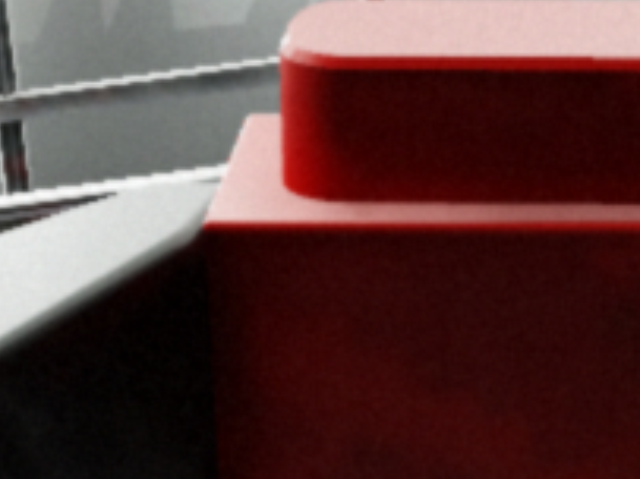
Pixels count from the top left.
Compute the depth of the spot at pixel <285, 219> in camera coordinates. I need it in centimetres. 9.7 cm
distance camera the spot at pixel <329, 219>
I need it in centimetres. 9.7 cm
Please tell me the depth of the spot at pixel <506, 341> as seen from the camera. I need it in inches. 3.9 in
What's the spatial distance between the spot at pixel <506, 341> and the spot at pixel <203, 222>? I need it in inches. 0.6 in
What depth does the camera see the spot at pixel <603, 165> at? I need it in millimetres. 97 mm
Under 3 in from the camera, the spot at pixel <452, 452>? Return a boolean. false
